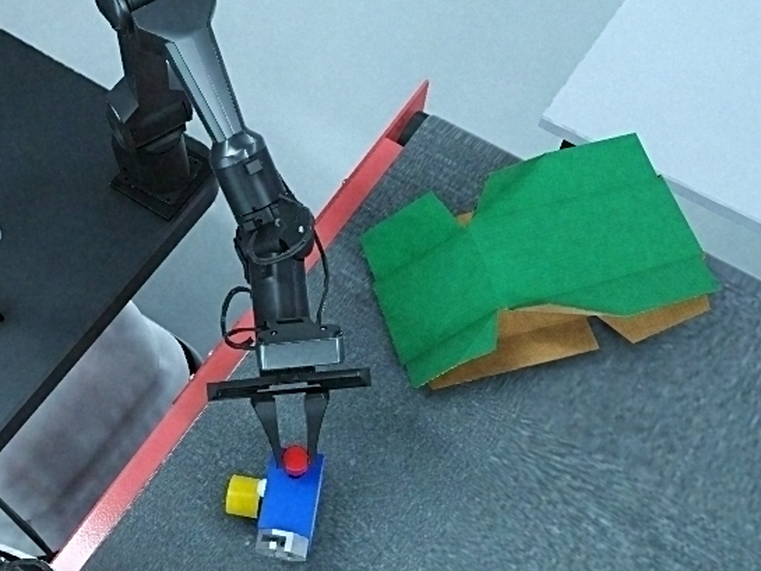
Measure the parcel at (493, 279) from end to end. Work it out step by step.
True size ≈ 36.1 cm
Opposite edges: (384, 317), (684, 216)
Apparent size = √((684 - 384)² + (317 - 216)²) = 317 px
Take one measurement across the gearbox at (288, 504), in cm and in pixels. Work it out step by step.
True size ≈ 5.6 cm
Opposite edges: (262, 500), (316, 509)
Apparent size = √((316 - 262)² + (509 - 500)²) = 55 px
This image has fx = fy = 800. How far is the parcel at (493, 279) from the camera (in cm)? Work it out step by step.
Depth = focal length · true size / apparent size = 800 · 36.1 / 317 = 91.1 cm
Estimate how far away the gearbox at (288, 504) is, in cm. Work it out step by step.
Depth = focal length · true size / apparent size = 800 · 5.6 / 55 = 81.5 cm
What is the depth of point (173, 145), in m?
1.018
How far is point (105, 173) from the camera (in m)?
1.126
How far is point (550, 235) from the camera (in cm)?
92.1
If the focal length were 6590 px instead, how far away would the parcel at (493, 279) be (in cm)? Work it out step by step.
Depth = focal length · true size / apparent size = 6590 · 36.1 / 317 = 750.5 cm
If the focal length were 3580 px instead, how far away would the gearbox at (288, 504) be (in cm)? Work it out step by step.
Depth = focal length · true size / apparent size = 3580 · 5.6 / 55 = 364.5 cm
